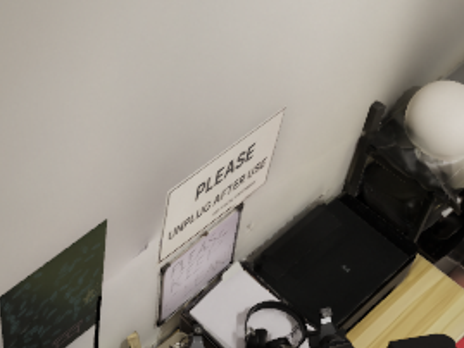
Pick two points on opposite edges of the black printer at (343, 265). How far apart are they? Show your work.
Physical size: about 36.1 cm
Edge pixels: (298, 220), (381, 303)
Size in the image = sqrt((381 - 298)^2 + (303 - 220)^2) = 117 px
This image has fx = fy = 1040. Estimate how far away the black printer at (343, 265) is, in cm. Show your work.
Depth = focal length * physical size / size in the image = 1040 * 36.1 / 117 = 320.9 cm
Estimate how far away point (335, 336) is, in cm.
267.3
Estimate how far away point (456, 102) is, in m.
3.003
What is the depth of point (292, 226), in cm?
311.4
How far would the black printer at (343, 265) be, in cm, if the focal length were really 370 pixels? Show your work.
Depth = focal length * physical size / size in the image = 370 * 36.1 / 117 = 114.2 cm
